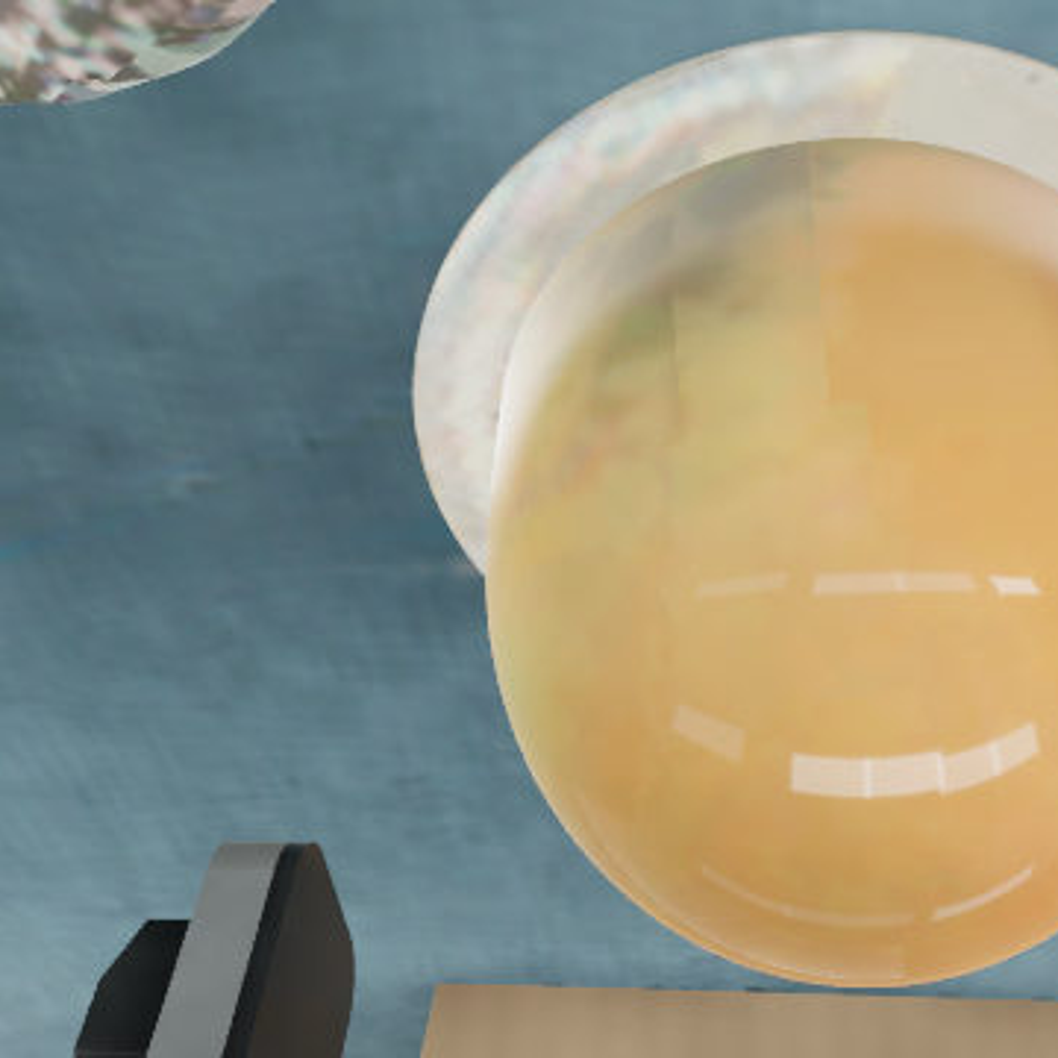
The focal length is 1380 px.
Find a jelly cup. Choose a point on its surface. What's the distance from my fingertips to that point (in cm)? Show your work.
Where the fingertips would meet: pixel (852, 840), depth ≈ 11.8 cm
Jelly cup: pixel (806, 456), depth ≈ 10.2 cm
Ahead = object depth - fingertip depth = 10.2 - 11.8 = -1.6 cm
Right of the fingertips ≈ -0.5 cm
Down from the fingertips ≈ -3.2 cm
Distance = sqrt(ahead^2 + right^2 + down^2) = sqrt((-1.6)^2 + (-0.5)^2 + (-3.2)^2) = 3.6 cm
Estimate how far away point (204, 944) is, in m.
0.098
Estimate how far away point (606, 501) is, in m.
0.108
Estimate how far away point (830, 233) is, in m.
0.115
